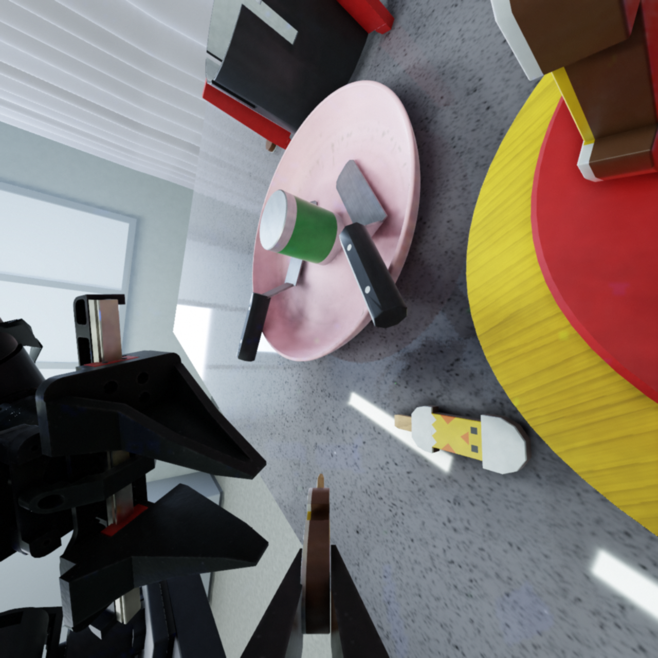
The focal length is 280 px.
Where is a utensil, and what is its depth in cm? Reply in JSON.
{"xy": [384, 288], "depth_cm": 14.7}
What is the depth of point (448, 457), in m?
0.163
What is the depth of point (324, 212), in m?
0.236
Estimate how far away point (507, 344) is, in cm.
9.6
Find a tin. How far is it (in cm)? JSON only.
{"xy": [309, 229], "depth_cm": 22.4}
